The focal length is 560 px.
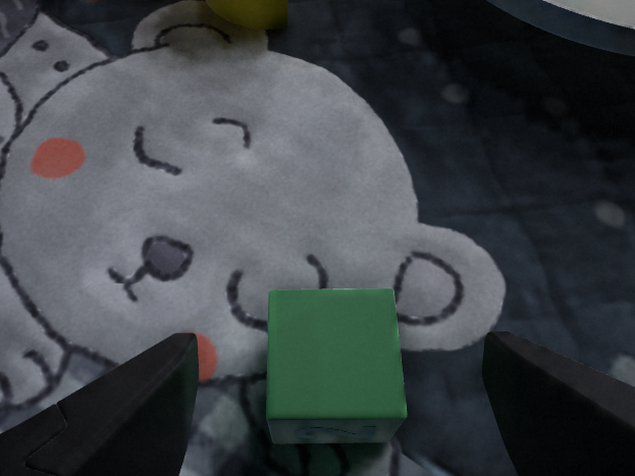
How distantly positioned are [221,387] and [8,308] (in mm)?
65

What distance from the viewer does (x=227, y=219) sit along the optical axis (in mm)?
171

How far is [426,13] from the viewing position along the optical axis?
0.723 feet

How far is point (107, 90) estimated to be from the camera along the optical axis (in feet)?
0.639

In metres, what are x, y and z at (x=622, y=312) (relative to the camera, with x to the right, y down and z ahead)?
(0.084, 0.021, 0.159)

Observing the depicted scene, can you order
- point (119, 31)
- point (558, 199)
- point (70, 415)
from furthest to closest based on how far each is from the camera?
point (119, 31) > point (558, 199) > point (70, 415)

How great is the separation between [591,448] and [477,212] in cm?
10.5

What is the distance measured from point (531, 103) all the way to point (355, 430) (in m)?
0.133

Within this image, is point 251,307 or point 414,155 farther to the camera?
point 414,155

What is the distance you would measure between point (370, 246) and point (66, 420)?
11.0 cm

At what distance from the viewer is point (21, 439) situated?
0.212 ft

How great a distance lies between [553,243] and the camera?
0.556ft

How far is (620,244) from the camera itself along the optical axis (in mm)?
170

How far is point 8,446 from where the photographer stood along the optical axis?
0.207 feet

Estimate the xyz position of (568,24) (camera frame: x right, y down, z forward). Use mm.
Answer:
(80, -68, 179)

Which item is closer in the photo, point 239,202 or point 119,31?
point 239,202

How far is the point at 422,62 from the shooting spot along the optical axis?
0.207m
